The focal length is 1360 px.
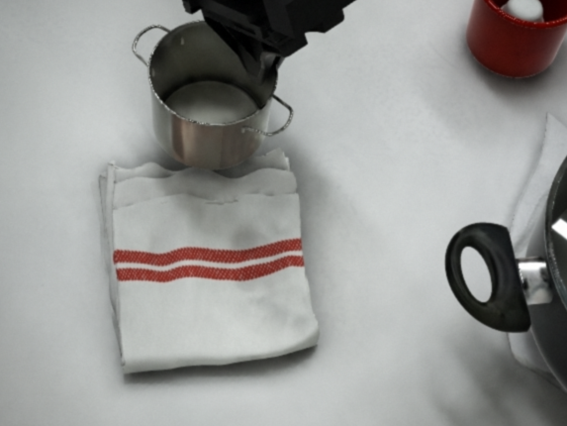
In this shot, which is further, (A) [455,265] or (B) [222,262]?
(B) [222,262]

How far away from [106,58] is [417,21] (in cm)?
26.6

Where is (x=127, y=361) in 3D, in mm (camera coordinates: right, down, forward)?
(-111, 105, 965)

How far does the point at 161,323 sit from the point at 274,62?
0.207 metres

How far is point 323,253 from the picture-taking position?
3.424ft

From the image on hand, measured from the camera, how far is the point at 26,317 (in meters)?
0.999

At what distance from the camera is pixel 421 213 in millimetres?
1067

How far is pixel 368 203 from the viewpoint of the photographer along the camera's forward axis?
106.8 centimetres

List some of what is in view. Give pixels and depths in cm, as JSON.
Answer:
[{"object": "white towel", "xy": [169, 232], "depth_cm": 101.9}, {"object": "silver pot", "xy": [200, 119], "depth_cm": 105.1}, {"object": "black pot", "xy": [535, 309], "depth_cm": 96.2}]

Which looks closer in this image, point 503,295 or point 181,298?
point 503,295

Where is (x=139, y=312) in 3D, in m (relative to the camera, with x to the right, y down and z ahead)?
(-0.105, 0.072, 0.986)

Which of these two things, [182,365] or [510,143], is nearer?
[182,365]

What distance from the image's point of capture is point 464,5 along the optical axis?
117.3 cm

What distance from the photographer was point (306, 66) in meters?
1.129

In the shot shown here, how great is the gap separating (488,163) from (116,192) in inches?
11.79

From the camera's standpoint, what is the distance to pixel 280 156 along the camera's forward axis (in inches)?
41.33

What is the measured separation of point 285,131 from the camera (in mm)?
1096

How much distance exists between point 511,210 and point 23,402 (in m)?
0.404
